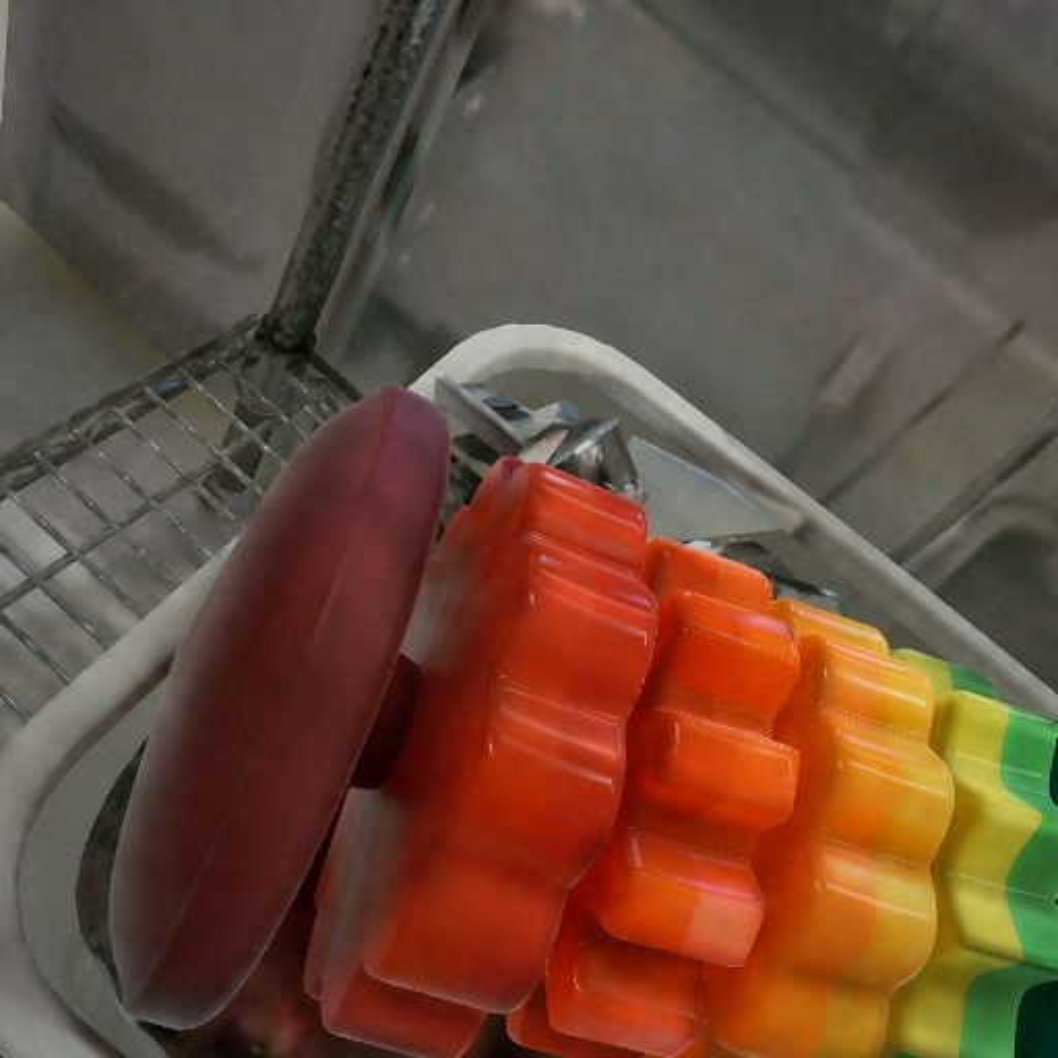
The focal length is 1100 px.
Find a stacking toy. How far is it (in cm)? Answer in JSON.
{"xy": [327, 670], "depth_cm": 19.5}
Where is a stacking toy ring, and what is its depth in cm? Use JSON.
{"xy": [484, 842], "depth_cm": 20.8}
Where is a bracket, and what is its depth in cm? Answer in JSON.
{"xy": [484, 410], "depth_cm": 35.2}
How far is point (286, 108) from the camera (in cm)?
52.3
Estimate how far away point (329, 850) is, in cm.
30.4
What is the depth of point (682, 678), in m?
0.24
